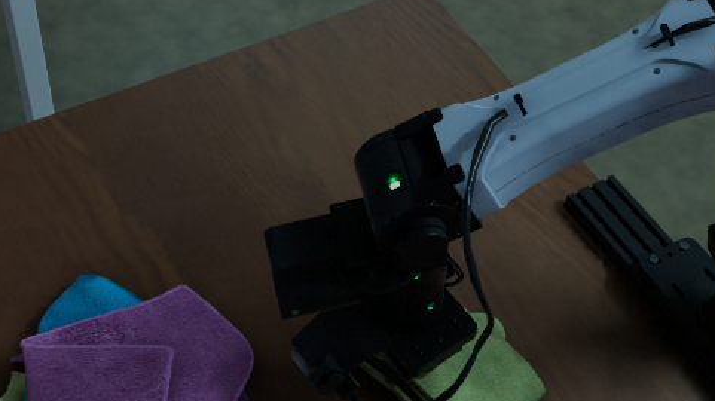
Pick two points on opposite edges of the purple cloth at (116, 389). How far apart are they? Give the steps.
Real span: about 17.9 cm
Endpoints: (27, 389), (243, 389)
Span in pixels = 243 - 27 = 216 px
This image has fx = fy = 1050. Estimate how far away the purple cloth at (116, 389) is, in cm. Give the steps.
Depth = focal length * real span / span in pixels = 1050 * 17.9 / 216 = 87.0 cm
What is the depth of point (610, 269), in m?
1.052
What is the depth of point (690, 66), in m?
0.611
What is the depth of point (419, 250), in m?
0.668
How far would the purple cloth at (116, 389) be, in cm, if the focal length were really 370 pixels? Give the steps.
Depth = focal length * real span / span in pixels = 370 * 17.9 / 216 = 30.7 cm
